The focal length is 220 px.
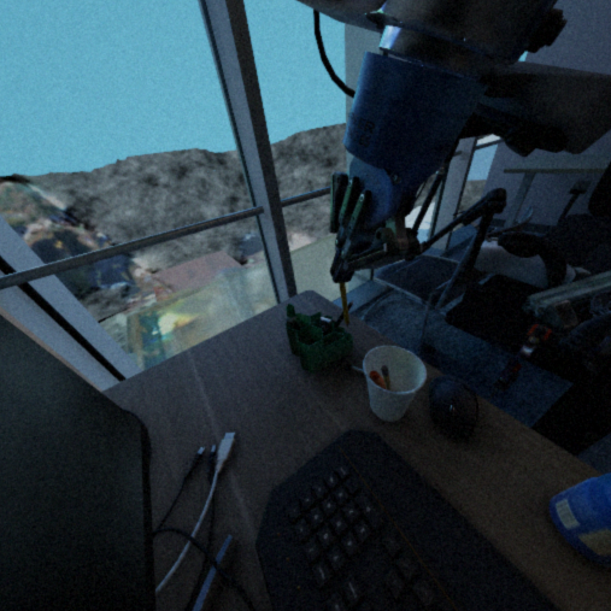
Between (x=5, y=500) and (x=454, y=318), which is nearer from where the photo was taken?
(x=5, y=500)

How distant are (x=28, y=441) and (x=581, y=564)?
20.74 inches

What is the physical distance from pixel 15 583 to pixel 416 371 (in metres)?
0.40

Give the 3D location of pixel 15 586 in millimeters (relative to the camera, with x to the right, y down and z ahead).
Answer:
(-152, 148, 114)

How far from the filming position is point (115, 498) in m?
0.20

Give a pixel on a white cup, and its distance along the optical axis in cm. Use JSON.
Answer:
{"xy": [397, 362], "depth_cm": 36.8}

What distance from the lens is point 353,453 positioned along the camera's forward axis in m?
0.31

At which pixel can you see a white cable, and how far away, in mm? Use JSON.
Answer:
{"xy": [225, 456], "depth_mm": 345}

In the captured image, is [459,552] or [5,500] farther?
[459,552]

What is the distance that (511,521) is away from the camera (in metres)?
0.26

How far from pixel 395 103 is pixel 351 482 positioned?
37.7 centimetres

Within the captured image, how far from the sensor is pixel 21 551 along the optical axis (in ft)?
0.40

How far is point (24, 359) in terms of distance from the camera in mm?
183

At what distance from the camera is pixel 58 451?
17.1 cm

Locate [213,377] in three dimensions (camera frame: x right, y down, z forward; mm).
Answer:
(-206, 165, 487)

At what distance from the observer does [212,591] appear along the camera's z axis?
23.9 centimetres

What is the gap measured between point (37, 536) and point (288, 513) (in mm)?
215

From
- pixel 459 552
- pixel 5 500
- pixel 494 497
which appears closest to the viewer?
pixel 5 500

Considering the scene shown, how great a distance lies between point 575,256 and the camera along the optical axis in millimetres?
677
